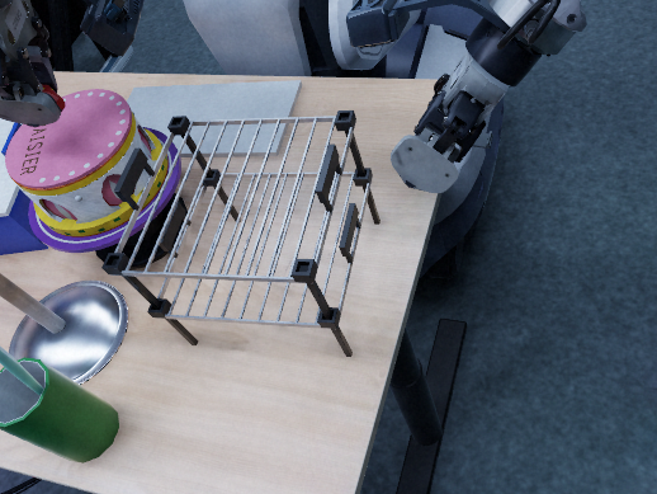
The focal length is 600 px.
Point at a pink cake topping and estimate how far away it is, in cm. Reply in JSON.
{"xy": [98, 135], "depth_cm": 61.6}
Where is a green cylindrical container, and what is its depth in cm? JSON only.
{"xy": [61, 417], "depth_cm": 53.9}
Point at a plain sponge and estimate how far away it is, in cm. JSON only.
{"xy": [78, 186], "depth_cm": 59.7}
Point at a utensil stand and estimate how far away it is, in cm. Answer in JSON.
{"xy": [66, 337], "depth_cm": 66.5}
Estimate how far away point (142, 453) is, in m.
0.595
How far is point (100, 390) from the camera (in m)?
0.643
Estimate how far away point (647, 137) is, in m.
1.460
